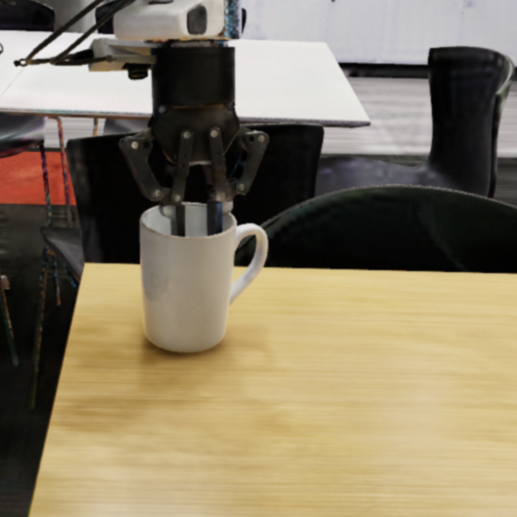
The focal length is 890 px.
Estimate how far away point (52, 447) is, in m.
0.70
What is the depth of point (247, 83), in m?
2.03
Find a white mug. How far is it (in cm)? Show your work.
Location: (191, 279)
Endpoints: (204, 203), (204, 350)
Apparent span = 350 - 203 = 147 px
Real span ≈ 14.2 cm
Depth = focal length · real span / apparent span = 890 · 14.2 / 147 = 86.0 cm
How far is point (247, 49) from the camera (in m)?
2.37
